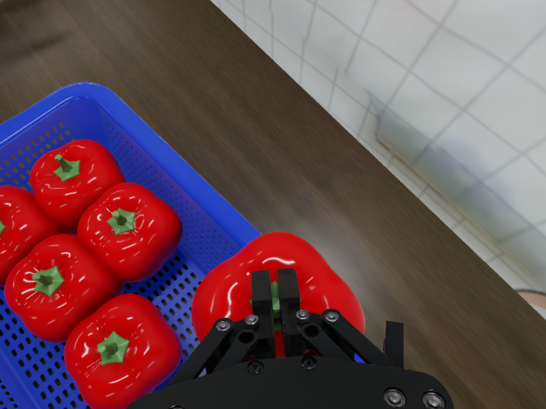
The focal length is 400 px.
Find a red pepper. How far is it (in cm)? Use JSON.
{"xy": [124, 216], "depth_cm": 32.5}
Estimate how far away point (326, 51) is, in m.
0.510
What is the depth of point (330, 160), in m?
0.460
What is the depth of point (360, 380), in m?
0.115
